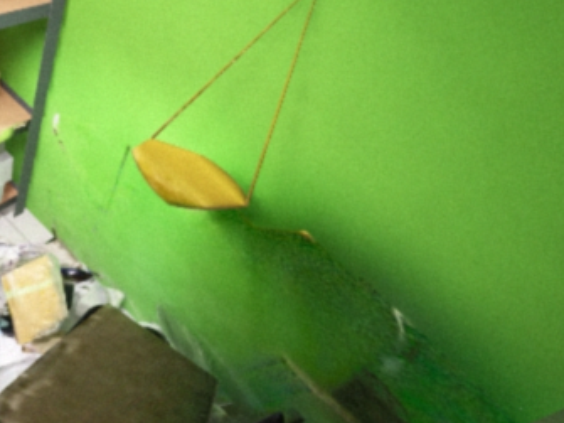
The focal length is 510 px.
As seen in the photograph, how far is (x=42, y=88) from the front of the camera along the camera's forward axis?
116.3 cm

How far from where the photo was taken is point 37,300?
1317 millimetres

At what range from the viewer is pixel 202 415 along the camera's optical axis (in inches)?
39.57

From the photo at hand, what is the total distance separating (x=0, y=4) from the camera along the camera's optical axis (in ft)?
3.086

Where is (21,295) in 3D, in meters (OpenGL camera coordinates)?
(-0.666, -0.200, -1.320)

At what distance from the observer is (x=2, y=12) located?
36.60 inches

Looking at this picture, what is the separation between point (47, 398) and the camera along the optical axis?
2.956 feet

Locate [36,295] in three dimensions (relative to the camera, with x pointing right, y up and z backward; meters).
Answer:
(-0.627, -0.199, -1.320)

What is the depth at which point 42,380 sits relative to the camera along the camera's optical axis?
912 mm

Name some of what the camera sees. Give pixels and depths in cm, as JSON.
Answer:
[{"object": "yellow hanging bag", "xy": [196, 189], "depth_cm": 91.5}]

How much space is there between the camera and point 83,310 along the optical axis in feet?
4.733
